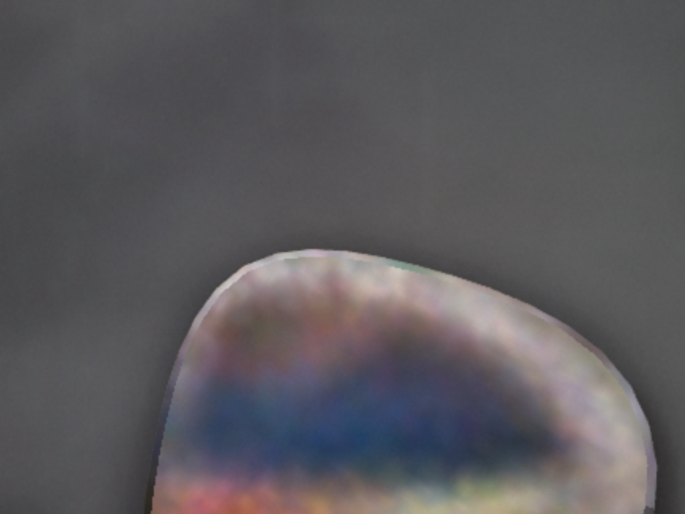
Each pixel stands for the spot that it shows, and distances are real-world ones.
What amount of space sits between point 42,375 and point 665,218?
91 millimetres

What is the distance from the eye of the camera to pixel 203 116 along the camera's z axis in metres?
0.14

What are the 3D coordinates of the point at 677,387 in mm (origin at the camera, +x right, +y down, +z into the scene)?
(44, 17, 125)

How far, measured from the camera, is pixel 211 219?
0.14 m

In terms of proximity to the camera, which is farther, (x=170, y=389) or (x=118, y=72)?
(x=118, y=72)

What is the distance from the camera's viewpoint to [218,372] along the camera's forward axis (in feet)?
0.41

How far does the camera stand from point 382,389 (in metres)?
0.12

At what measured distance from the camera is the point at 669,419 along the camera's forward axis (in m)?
0.12

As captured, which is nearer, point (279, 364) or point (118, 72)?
point (279, 364)

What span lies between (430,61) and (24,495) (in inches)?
3.37

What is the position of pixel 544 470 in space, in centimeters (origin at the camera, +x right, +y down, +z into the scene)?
(2.5, 2.6, 11.7)

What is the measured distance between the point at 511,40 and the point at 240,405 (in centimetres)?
6.9

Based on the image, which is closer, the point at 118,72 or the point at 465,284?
the point at 465,284

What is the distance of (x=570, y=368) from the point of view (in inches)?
4.77

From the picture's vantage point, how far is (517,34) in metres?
0.14

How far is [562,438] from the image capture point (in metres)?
0.12

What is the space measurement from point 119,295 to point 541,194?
63 millimetres

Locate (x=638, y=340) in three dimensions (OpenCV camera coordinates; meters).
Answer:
(0.040, 0.011, 0.128)

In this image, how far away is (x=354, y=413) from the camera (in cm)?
12.2

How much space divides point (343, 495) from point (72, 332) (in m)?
0.05
